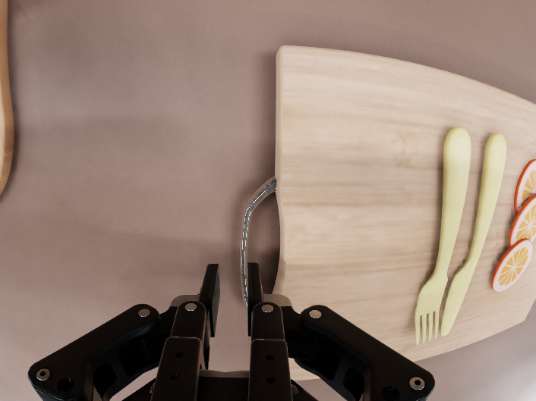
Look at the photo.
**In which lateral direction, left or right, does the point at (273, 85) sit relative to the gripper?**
right

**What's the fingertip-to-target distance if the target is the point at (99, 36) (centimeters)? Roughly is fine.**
roughly 17 cm

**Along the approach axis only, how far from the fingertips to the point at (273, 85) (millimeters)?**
roughly 24 mm

